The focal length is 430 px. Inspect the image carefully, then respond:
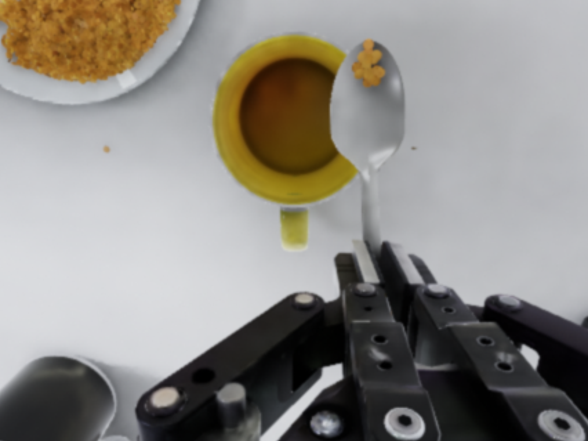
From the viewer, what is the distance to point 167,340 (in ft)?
1.161

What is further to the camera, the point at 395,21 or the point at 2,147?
the point at 2,147

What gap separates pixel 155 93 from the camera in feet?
0.999

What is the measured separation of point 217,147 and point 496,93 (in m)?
0.201

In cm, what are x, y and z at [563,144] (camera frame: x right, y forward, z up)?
(18.9, 31.1, 5.3)

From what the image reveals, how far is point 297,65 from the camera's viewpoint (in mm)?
293

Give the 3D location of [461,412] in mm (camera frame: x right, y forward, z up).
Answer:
(33, 83, -38)

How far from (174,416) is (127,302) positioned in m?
0.289

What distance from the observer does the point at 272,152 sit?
307mm

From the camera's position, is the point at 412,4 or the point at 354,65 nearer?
the point at 354,65

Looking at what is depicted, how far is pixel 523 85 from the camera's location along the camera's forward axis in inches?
11.85

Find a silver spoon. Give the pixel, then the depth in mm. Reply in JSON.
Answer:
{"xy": [355, 136], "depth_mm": 187}

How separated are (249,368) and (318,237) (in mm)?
238

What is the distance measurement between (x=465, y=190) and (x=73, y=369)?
336mm

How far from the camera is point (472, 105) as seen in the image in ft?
0.999

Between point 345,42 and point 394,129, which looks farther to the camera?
point 345,42

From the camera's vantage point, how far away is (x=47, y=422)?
291 mm

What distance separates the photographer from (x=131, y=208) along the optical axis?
32.5cm
